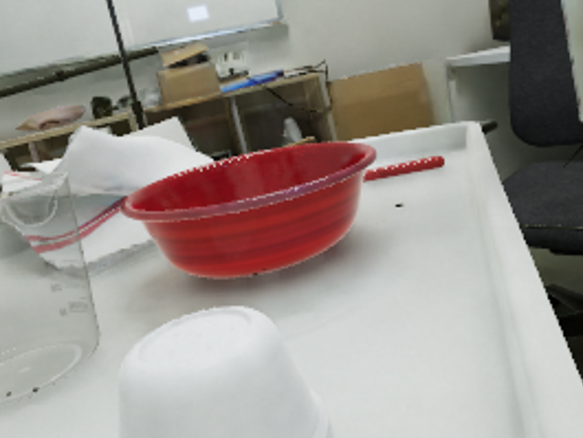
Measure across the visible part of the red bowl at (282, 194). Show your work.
Real span: about 12.4 cm
Edges: (150, 237), (360, 190)
Apparent span = sqrt((360 - 150)^2 + (237 - 190)^2) = 215 px
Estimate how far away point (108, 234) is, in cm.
46.0
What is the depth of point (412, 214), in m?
0.392
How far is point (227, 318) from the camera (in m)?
0.103
